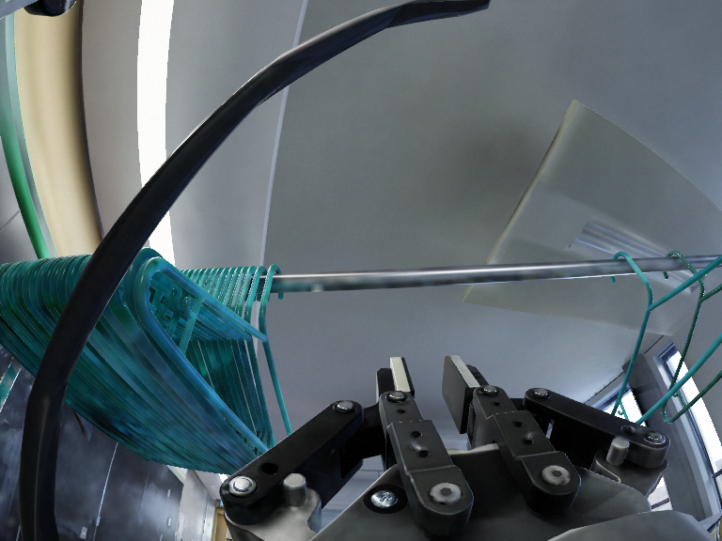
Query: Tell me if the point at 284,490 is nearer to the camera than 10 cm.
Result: Yes.
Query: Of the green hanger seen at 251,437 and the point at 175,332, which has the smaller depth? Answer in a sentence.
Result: Looking at the green hanger seen at 251,437 and the point at 175,332, the camera sits closer to the green hanger seen at 251,437.
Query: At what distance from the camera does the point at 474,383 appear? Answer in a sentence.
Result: The point at 474,383 has a depth from the camera of 12.6 cm.
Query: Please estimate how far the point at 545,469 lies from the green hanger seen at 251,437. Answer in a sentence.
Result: The direct distance between the point at 545,469 and the green hanger seen at 251,437 works out to 30.0 cm.
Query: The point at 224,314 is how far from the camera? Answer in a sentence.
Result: Along the camera's viewing axis, the point at 224,314 is 27.4 cm out.
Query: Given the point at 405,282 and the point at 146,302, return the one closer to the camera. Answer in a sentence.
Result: Between the point at 146,302 and the point at 405,282, the nearer to the camera turns out to be the point at 146,302.
